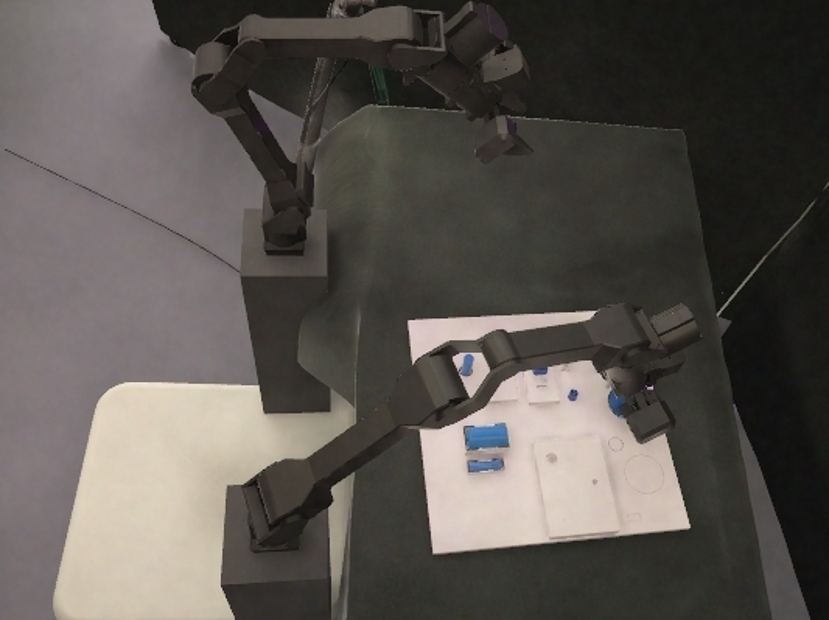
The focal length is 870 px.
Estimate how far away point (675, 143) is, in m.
1.73
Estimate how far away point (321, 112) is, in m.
1.64
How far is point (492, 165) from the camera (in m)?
1.63
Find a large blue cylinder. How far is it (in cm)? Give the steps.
Position in the image: (476, 435)
Opposite edges: (466, 437), (508, 437)
Apparent span = 508 − 466 = 42 px
Actual span ≈ 6.3 cm
Distance = focal length × actual span / apparent span = 870 × 6.3 / 42 = 130.5 cm
